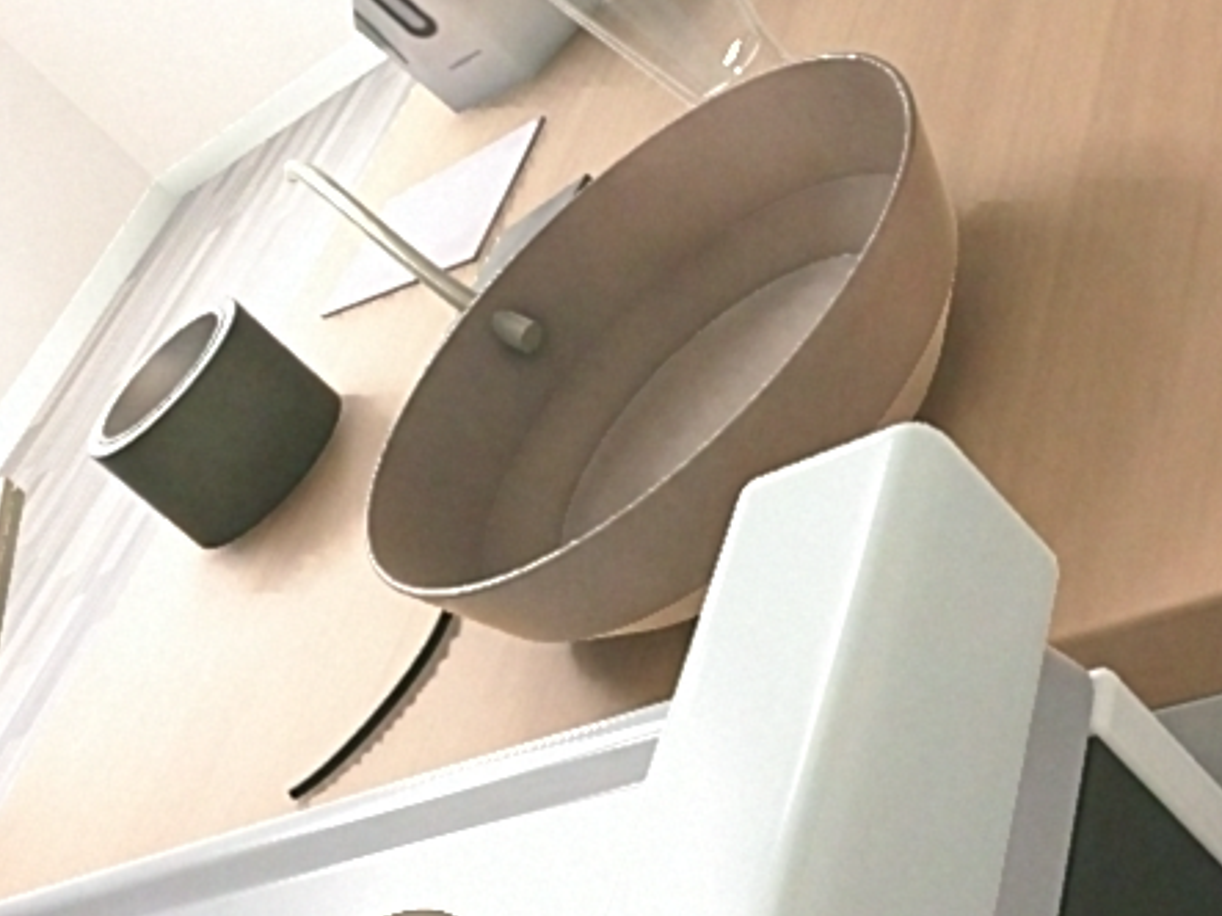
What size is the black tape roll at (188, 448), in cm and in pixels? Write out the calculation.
Physical span ≈ 9.1 cm
Opposite edges: (146, 503), (288, 347)
Apparent span = sqrt((288 - 146)^2 + (503 - 347)^2) = 211 px
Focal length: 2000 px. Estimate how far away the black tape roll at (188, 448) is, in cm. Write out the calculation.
Distance = focal length * physical span / apparent span = 2000 * 9.1 / 211 = 86.3 cm
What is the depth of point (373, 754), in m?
0.643
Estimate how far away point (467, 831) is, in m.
0.509
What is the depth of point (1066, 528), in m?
0.473
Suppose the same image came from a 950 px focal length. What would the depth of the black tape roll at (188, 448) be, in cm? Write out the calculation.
Distance = focal length * physical span / apparent span = 950 * 9.1 / 211 = 41.0 cm
